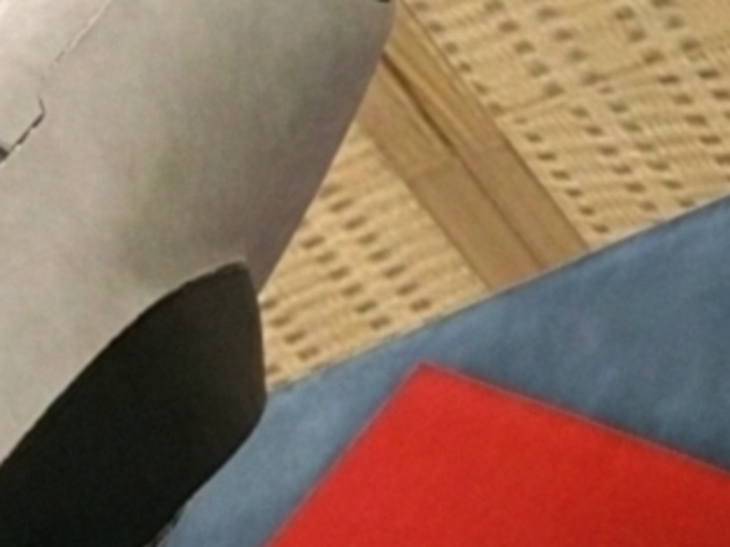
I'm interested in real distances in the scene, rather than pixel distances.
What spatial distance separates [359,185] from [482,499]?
497 millimetres

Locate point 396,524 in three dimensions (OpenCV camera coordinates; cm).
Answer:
(0.8, 6.6, 66.1)

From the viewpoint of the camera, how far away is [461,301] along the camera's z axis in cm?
116.8

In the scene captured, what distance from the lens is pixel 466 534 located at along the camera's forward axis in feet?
2.10

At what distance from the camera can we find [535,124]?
1070 millimetres

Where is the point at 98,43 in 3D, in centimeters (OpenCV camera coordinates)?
(-4.1, -3.6, 39.0)

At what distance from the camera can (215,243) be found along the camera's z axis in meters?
0.40

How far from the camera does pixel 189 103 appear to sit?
39.5 cm

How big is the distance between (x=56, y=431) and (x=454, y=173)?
77.3 cm

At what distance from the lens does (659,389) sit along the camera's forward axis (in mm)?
652

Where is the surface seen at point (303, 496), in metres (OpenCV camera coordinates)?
(-0.017, 0.063, 0.713)

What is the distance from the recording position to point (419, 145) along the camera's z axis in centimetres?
110.9

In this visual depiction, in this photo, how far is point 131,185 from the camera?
1.242 feet

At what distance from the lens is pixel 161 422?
0.37 m
